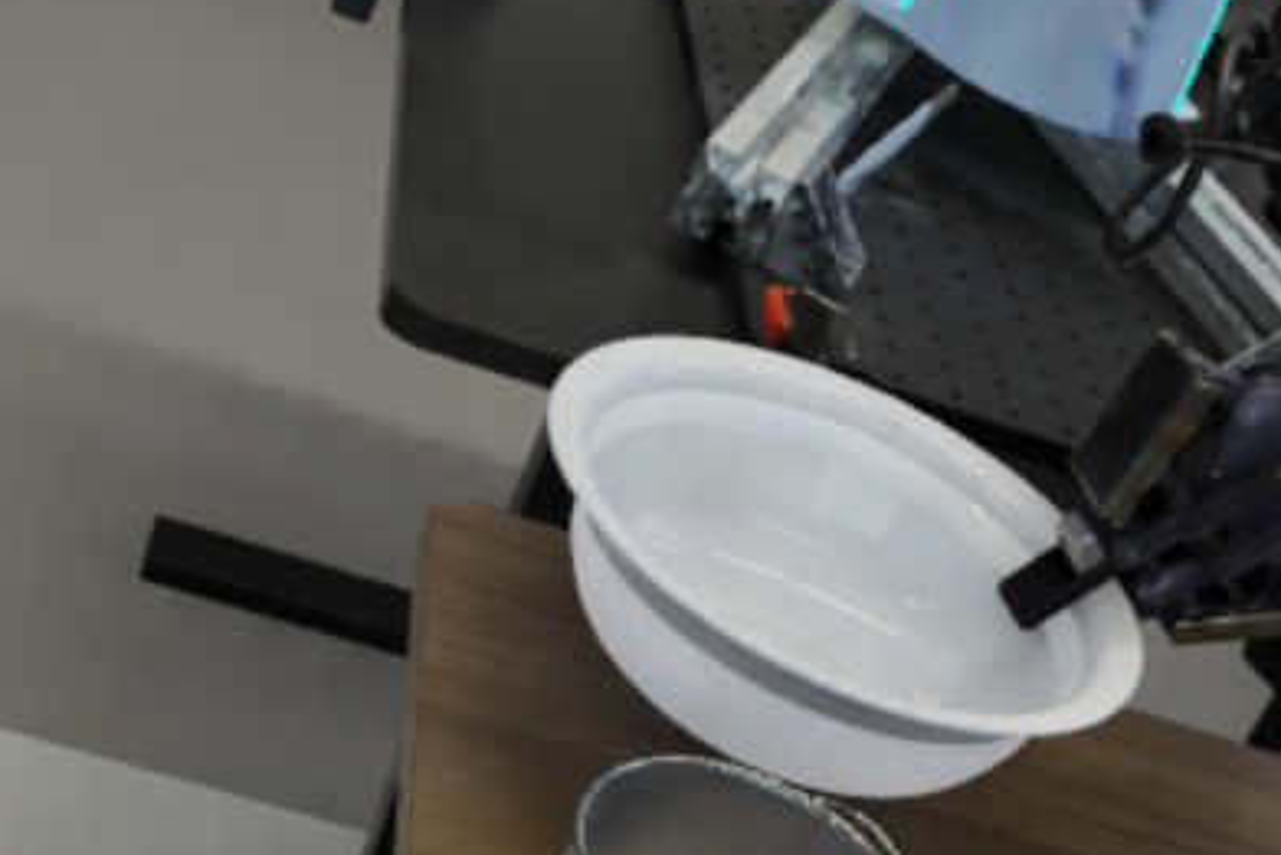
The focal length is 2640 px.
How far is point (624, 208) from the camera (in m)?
1.11
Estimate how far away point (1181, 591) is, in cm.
90.3
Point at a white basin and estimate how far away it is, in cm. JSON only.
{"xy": [725, 584], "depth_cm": 91.4}
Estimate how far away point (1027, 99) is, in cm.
124.0
